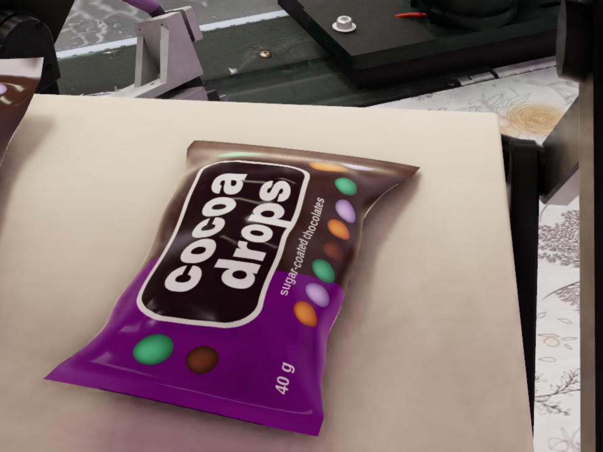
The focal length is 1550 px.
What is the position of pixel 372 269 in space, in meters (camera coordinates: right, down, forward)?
(0.019, 0.012, 0.423)

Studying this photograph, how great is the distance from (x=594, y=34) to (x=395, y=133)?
15.6 centimetres

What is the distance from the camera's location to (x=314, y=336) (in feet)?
1.237

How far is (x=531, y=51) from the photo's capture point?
1026 mm

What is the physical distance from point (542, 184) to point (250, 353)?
0.495 feet

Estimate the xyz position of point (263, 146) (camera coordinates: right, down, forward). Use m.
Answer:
(-0.012, -0.024, 0.470)

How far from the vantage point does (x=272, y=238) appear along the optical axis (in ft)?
1.308

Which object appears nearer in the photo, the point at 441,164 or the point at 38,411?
the point at 38,411

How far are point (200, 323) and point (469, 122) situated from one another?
0.148 meters

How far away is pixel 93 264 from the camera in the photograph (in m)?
0.421

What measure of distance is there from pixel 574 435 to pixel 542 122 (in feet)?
0.938

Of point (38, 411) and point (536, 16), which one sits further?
point (536, 16)

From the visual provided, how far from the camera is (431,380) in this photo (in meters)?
0.385

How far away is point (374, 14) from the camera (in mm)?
1002

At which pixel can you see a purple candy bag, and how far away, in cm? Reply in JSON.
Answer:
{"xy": [223, 277], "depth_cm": 38.6}

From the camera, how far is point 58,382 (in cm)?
38.1

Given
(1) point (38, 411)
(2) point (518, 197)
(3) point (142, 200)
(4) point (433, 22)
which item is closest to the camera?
(1) point (38, 411)

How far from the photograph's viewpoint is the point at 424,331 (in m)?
0.401
